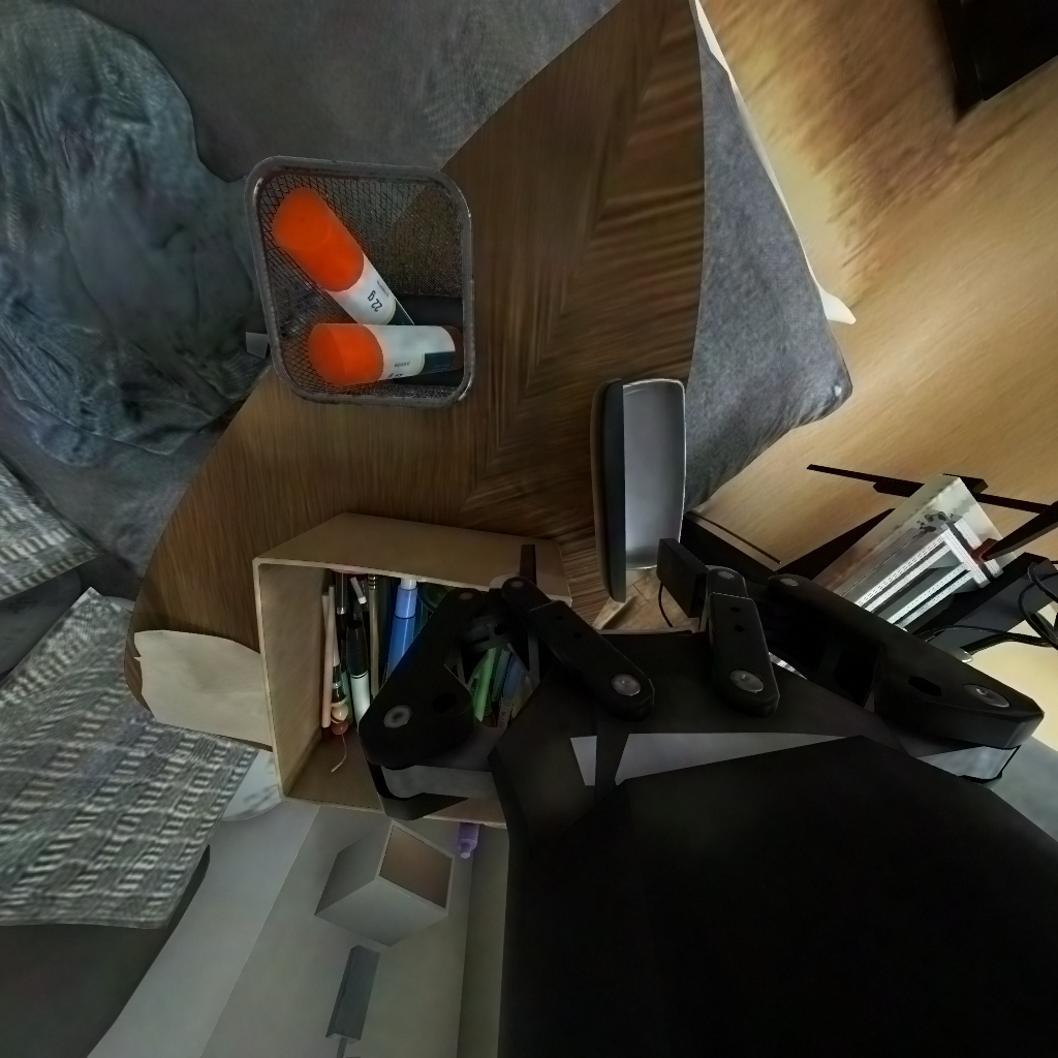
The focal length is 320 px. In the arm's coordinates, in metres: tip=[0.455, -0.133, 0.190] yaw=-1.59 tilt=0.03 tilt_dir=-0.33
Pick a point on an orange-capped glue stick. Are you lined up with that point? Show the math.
Orange-capped glue stick: at (371, 304)
Going straight down, the gripper lands at: (564, 496)
Gap right in the image ~ -0.118 m
Gap up in the image ~ 0.135 m
Image right, in the arm's axes = (cos(yaw), sin(yaw)) = (cos(-1.59), sin(-1.59)) = (-0.019, -1.000)
Image up, in the arm's axes = (-sin(yaw), cos(yaw)) = (1.000, -0.019)
Move = gap right * image right + gap up * image up = -0.118 * (-0.019, -1.000) + 0.135 * (1.000, -0.019) = (0.137, 0.115) m
Target = tip + move = (0.455, -0.133) + (0.137, 0.115) = (0.592, -0.018) m
Distance to move = sqrt(0.137**2 + 0.115**2) = 0.179 m
Lined up (within 0.02 m)? 0.179 >= 0.02, so no
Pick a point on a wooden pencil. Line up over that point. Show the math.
Wooden pencil: at (330, 655)
Going straight down, the gripper lands at: (564, 496)
Gap right in the image ~ -0.214 m
Gap up in the image ~ -0.119 m
Image right, in the arm's axes = (cos(yaw), sin(yaw)) = (cos(-1.59), sin(-1.59)) = (-0.019, -1.000)
Image up, in the arm's axes = (-sin(yaw), cos(yaw)) = (1.000, -0.019)
Move = gap right * image right + gap up * image up = -0.214 * (-0.019, -1.000) + (-0.119) * (1.000, -0.019) = (-0.115, 0.216) m
Target = tip + move = (0.455, -0.133) + (-0.115, 0.216) = (0.340, 0.083) m
Distance to move = sqrt((-0.115)**2 + 0.216**2) = 0.245 m
Lined up before the move (within 0.02 m)? 0.245 >= 0.02, so no
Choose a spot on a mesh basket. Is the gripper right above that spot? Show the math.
Mesh basket: at (422, 313)
Going straight down, the gripper lands at: (564, 496)
Gap right in the image ~ -0.108 m
Gap up in the image ~ 0.149 m
Image right, in the arm's axes = (cos(yaw), sin(yaw)) = (cos(-1.59), sin(-1.59)) = (-0.019, -1.000)
Image up, in the arm's axes = (-sin(yaw), cos(yaw)) = (1.000, -0.019)
Move = gap right * image right + gap up * image up = -0.108 * (-0.019, -1.000) + 0.149 * (1.000, -0.019) = (0.151, 0.105) m
Target = tip + move = (0.455, -0.133) + (0.151, 0.105) = (0.606, -0.028) m
Distance to move = sqrt(0.151**2 + 0.105**2) = 0.184 m
Lined up (within 0.02 m)? 0.184 >= 0.02, so no
